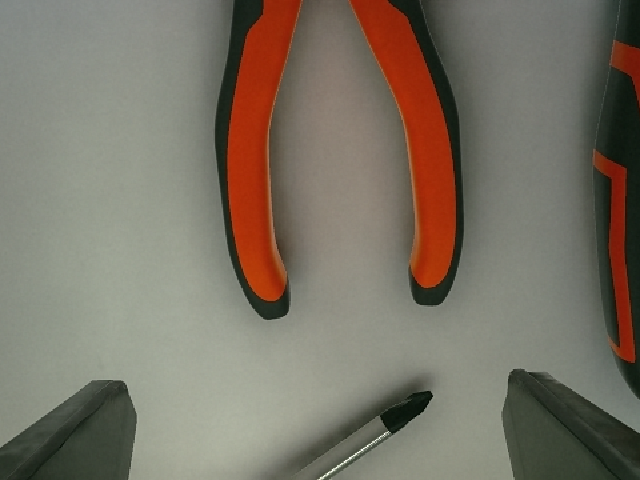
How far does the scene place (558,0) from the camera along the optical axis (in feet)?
0.666

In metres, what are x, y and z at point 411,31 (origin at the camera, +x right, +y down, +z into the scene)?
(0.019, -0.044, 0.188)

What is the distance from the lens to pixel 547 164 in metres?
0.216

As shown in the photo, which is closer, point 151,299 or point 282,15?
point 282,15

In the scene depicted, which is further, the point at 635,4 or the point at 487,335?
the point at 487,335

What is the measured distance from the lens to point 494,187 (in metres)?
0.218

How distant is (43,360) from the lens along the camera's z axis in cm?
23.3

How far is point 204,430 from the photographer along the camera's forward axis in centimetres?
24.0

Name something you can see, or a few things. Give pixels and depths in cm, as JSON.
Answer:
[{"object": "orange long nose pliers", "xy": [270, 26], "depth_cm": 18.8}]

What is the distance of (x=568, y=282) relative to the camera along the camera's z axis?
0.742 feet

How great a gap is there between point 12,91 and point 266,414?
105 millimetres

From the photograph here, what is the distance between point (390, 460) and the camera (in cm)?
24.4

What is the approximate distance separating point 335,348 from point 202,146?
63 millimetres

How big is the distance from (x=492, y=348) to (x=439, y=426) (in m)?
0.026

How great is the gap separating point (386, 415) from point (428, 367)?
0.055 ft

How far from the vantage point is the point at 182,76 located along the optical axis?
0.684ft

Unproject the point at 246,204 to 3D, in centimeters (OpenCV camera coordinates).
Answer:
(-1.7, -0.8, 20.0)

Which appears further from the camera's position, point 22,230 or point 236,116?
point 22,230
